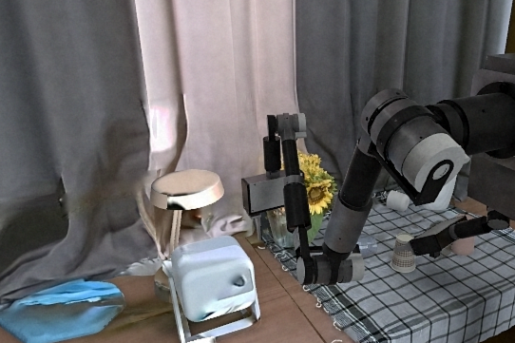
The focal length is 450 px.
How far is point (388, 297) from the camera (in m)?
1.176
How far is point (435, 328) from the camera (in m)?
1.103
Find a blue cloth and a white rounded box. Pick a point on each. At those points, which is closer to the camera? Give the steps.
Blue cloth: pixel (68, 301), depth ≈ 112.1 cm
White rounded box: pixel (230, 284), depth ≈ 98.6 cm
Comparison: 98.6 < 112.1
Answer: white rounded box
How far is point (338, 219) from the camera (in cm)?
81.6
